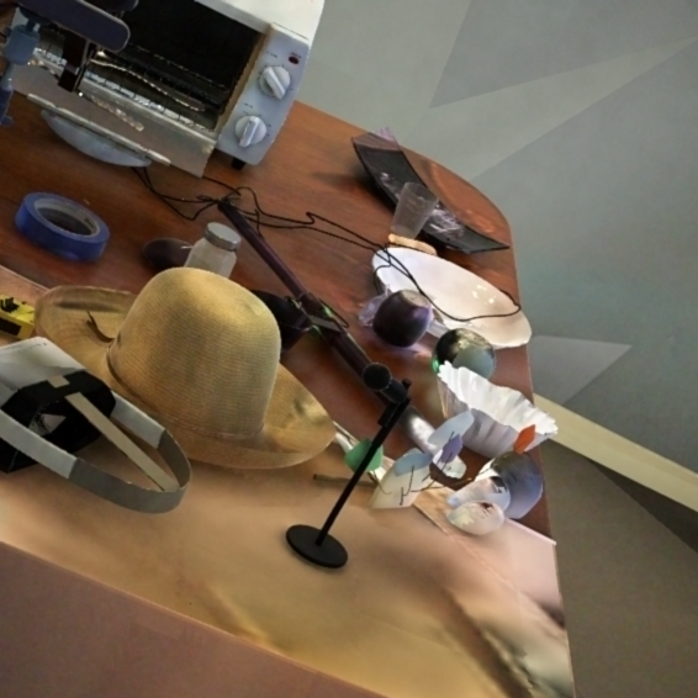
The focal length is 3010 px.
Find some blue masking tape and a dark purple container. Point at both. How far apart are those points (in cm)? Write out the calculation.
Blue masking tape: at (95, 243), depth: about 344.6 cm
Dark purple container: at (398, 326), depth: about 362.4 cm
Offset in the image plane: about 36.5 cm
Depth offset = 362.4 - 344.6 = 17.8 cm
Distance = sqrt(offset in the image plane^2 + depth offset^2) = sqrt(36.5^2 + 17.8^2) = 40.6 cm
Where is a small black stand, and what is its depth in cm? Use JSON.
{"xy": [324, 550], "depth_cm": 307.5}
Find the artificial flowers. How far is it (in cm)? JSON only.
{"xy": [389, 491], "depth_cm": 322.3}
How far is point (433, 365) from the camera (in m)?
3.616
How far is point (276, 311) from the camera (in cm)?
351.3
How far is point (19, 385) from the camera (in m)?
2.908
